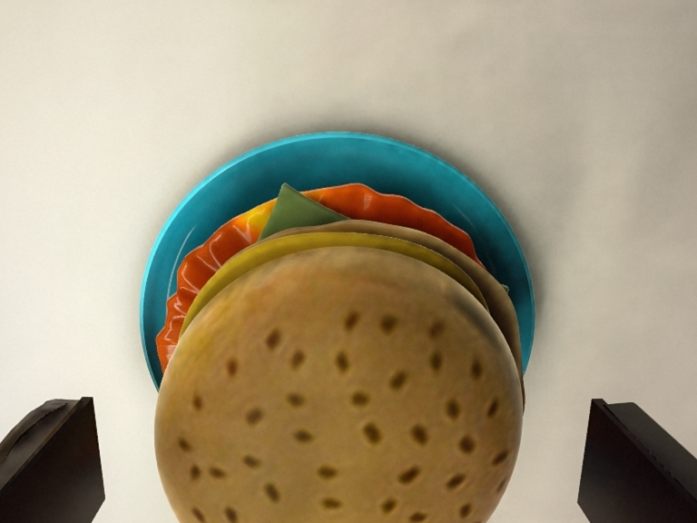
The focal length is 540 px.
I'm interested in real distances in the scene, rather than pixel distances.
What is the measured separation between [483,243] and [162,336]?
8.1cm

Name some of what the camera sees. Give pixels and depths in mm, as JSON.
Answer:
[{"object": "toy hamburger", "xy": [397, 411], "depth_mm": 80}]

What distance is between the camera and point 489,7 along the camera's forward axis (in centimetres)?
12.9

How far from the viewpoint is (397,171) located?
132 mm

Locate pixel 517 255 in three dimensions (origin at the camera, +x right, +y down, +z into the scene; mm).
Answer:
(41, -1, 135)

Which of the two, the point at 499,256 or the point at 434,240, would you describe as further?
the point at 499,256

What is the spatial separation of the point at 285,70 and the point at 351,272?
0.221ft

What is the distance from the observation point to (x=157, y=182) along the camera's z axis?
0.136m

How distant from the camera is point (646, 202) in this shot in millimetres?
144

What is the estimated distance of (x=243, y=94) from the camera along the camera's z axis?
131 millimetres

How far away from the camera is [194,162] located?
5.31 inches

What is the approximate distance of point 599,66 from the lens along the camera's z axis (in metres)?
0.134

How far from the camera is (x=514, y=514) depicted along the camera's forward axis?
0.169 meters

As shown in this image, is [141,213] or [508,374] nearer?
[508,374]

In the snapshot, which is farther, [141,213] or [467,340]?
[141,213]

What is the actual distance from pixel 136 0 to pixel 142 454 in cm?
12.2

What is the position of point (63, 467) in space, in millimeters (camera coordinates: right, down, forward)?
(-44, 32, 82)

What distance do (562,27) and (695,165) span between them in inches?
1.96
